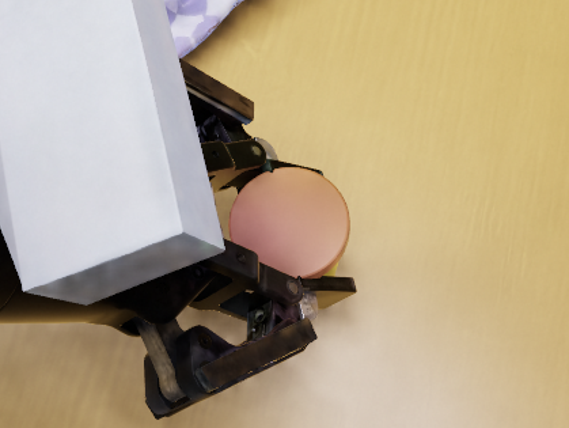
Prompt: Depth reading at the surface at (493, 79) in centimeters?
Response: I'd estimate 41.6 centimeters.

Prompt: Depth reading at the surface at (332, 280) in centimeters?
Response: I'd estimate 32.9 centimeters.

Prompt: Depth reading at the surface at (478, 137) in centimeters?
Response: I'd estimate 40.4 centimeters.

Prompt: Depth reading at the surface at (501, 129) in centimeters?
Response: I'd estimate 40.5 centimeters.

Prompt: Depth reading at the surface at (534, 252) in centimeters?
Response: I'd estimate 37.9 centimeters.

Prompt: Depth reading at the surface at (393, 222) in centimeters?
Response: I'd estimate 39.0 centimeters.

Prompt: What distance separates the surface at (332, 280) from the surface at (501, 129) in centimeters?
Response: My estimate is 14.1 centimeters.

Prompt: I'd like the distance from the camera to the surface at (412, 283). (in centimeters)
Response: The surface at (412, 283) sits about 37.8 centimeters away.

